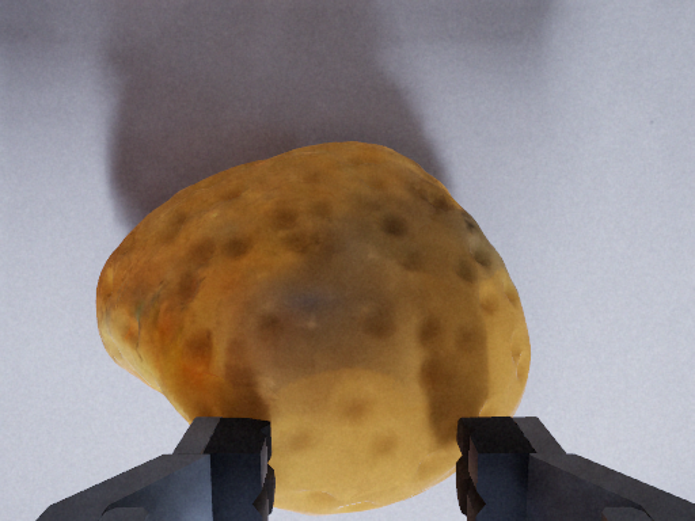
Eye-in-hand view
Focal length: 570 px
Distance of point (x=564, y=141) relative to point (x=361, y=46) (millimeters)?
76
Distance of point (x=283, y=172) relative to point (x=159, y=493) (millimeters)?
77
Distance of point (x=311, y=0) relative to point (x=452, y=84) (millimeters)?
54
Distance from camera to point (x=452, y=84): does it exceed 400 millimetres? Return a boolean.
False
Let me know the depth of point (x=311, y=0). Measure in millimeters.
185
